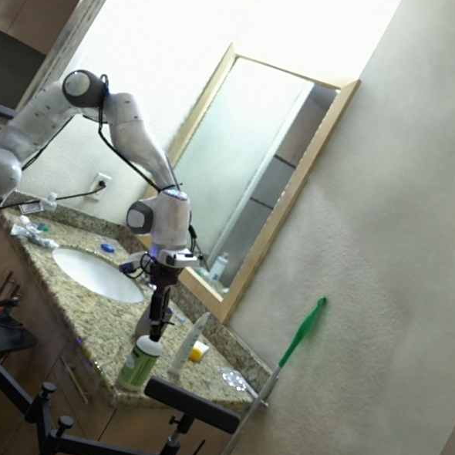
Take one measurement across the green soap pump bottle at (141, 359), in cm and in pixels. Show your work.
Actual size ~ 12.6 cm
Opposite edges: (125, 387), (152, 341)
Size in the image = sqrt((152 - 125)**2 + (387 - 341)**2) = 53 px
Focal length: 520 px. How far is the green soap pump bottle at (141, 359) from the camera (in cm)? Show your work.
Depth = focal length * actual size / size in the image = 520 * 12.6 / 53 = 123.6 cm
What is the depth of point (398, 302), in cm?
151.2
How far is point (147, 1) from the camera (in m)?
2.191
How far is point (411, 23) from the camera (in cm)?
188.5
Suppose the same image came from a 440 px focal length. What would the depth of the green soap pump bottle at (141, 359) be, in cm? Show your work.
Depth = focal length * actual size / size in the image = 440 * 12.6 / 53 = 104.6 cm
